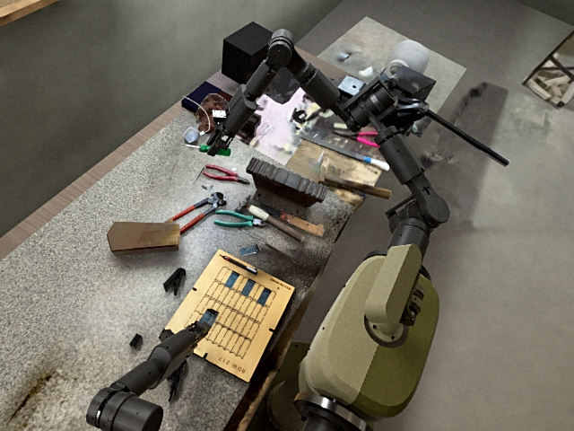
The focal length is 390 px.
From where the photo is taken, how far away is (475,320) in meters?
2.35

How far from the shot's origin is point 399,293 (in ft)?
2.06

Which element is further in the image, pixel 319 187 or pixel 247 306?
pixel 319 187

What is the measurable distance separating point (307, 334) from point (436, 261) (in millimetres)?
1019

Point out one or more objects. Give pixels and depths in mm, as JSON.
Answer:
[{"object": "dark grooved metal block", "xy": [291, 187], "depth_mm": 1213}, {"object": "green handled pliers", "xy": [260, 224], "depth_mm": 1238}, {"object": "brown block", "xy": [144, 236], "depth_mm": 1070}, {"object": "wooden board", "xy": [226, 339], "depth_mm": 1015}]

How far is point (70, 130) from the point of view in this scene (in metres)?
1.68

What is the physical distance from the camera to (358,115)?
1.05m

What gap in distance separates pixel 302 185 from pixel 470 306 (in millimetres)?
1713

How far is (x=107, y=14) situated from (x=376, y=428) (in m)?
2.19

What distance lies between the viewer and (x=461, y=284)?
2.48 meters

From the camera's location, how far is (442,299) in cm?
239.1

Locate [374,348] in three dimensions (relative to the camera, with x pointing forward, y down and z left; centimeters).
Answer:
(73.2, 24.9, -16.3)

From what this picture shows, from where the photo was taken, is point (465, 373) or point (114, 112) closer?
point (114, 112)

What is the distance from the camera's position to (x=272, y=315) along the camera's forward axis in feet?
3.52

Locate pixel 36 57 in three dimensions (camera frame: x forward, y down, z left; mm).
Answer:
(1370, -550, 876)

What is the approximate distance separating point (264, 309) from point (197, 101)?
2.877 ft

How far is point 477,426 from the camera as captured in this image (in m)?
2.01
